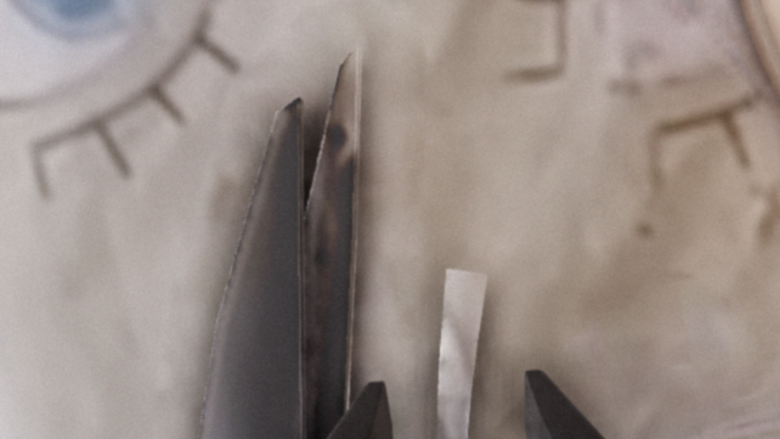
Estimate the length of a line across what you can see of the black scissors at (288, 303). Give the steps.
True size ≈ 2.4 cm
Opposite edges: (224, 293), (353, 313)
Size in the image = sqrt((353 - 224)^2 + (313 - 293)^2) = 131 px
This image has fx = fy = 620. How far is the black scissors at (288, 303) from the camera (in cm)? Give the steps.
Distance from the camera = focal length * true size / size in the image = 620 * 2.4 / 131 = 11.4 cm
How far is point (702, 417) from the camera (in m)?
0.124
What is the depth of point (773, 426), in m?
0.124
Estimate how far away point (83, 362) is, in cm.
12.3
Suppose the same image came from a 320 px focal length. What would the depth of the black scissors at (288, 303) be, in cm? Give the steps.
Distance from the camera = focal length * true size / size in the image = 320 * 2.4 / 131 = 5.9 cm
